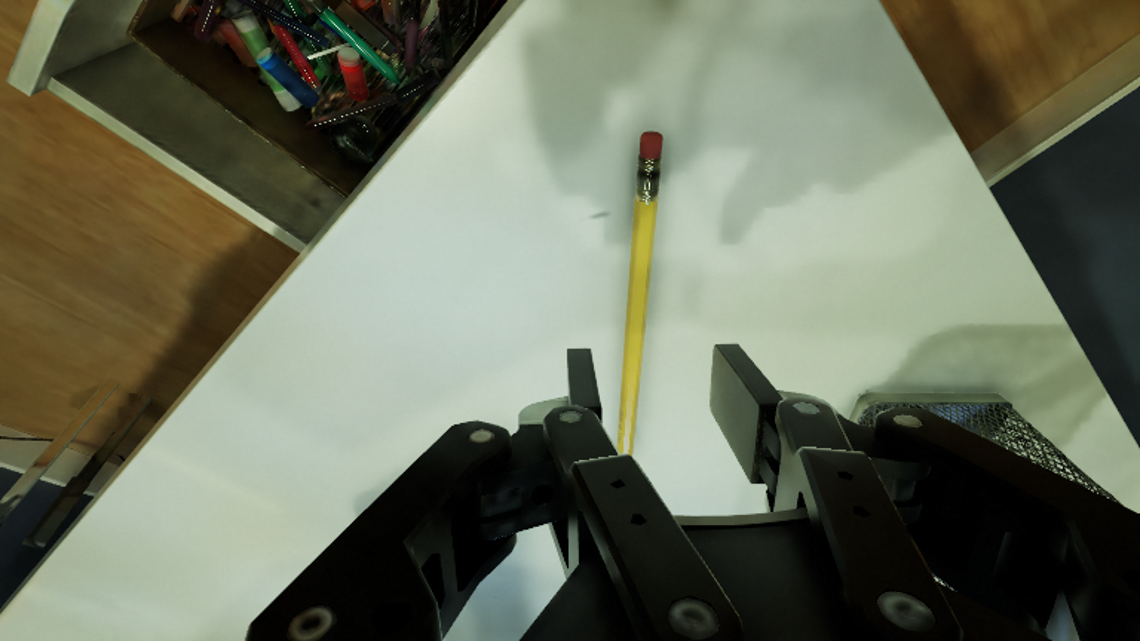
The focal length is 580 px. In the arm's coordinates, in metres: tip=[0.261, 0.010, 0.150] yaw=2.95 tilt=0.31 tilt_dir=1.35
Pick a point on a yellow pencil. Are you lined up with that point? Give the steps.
Yellow pencil: at (641, 254)
Going straight down, the gripper lands at: (628, 261)
Offset right in the image ≈ 0.004 m
Offset up in the image ≈ 0.008 m
Image right, in the arm's axes = (cos(yaw), sin(yaw)) = (cos(2.95), sin(2.95)) = (-0.982, 0.190)
Image up, in the arm's axes = (-sin(yaw), cos(yaw)) = (-0.190, -0.982)
Move = offset right × image right + offset up × image up = 0.004 × (-0.982, 0.190) + 0.008 × (-0.190, -0.982) = (-0.005, -0.007) m
New position = tip + move = (0.261, 0.010) + (-0.005, -0.007) = (0.256, 0.003) m
Length of the move = √((-0.005)² + (-0.007)²) = 0.009 m
Lined up (within 0.02 m)? 0.009 < 0.02, so yes
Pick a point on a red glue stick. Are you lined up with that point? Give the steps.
Red glue stick: at (352, 82)
Going straight down, the gripper lands at: (628, 261)
Offset right in the image ≈ -0.194 m
Offset up in the image ≈ -0.019 m (measured in the arm's xy plane; from this camera angle, the point appears above the landing spot)
Image right, in the arm's axes = (cos(yaw), sin(yaw)) = (cos(2.95), sin(2.95)) = (-0.982, 0.190)
Image up, in the arm's axes = (-sin(yaw), cos(yaw)) = (-0.190, -0.982)
Move = offset right × image right + offset up × image up = -0.194 × (-0.982, 0.190) + (-0.019) × (-0.190, -0.982) = (0.194, -0.018) m
New position = tip + move = (0.261, 0.010) + (0.194, -0.018) = (0.455, -0.008) m
Length of the move = √(0.194² + (-0.018)²) = 0.195 m
Lined up (within 0.02 m)? 0.195 ≥ 0.02, so no
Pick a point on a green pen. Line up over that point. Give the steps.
Green pen: at (389, 73)
Going straight down, the gripper lands at: (628, 261)
Offset right in the image ≈ -0.160 m
Offset up in the image ≈ -0.011 m (measured in the arm's xy plane; from this camera angle, the point appears above the landing spot)
Image right, in the arm's axes = (cos(yaw), sin(yaw)) = (cos(2.95), sin(2.95)) = (-0.982, 0.190)
Image up, in the arm's axes = (-sin(yaw), cos(yaw)) = (-0.190, -0.982)
Move = offset right × image right + offset up × image up = -0.160 × (-0.982, 0.190) + (-0.011) × (-0.190, -0.982) = (0.159, -0.020) m
New position = tip + move = (0.261, 0.010) + (0.159, -0.020) = (0.420, -0.010) m
Length of the move = √(0.159² + (-0.020)²) = 0.160 m
Lined up to begin with (within 0.02 m)? 0.160 ≥ 0.02, so no
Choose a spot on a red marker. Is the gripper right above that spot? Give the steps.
Red marker: at (308, 76)
Going straight down, the gripper lands at: (628, 261)
Offset right in the image ≈ -0.229 m
Offset up in the image ≈ -0.014 m (measured in the arm's xy plane; from this camera angle, the point appears above the landing spot)
Image right, in the arm's axes = (cos(yaw), sin(yaw)) = (cos(2.95), sin(2.95)) = (-0.982, 0.190)
Image up, in the arm's axes = (-sin(yaw), cos(yaw)) = (-0.190, -0.982)
Move = offset right × image right + offset up × image up = -0.229 × (-0.982, 0.190) + (-0.014) × (-0.190, -0.982) = (0.228, -0.030) m
New position = tip + move = (0.261, 0.010) + (0.228, -0.030) = (0.489, -0.020) m
Length of the move = √(0.228² + (-0.030)²) = 0.230 m
Lined up (within 0.02 m)? 0.230 ≥ 0.02, so no
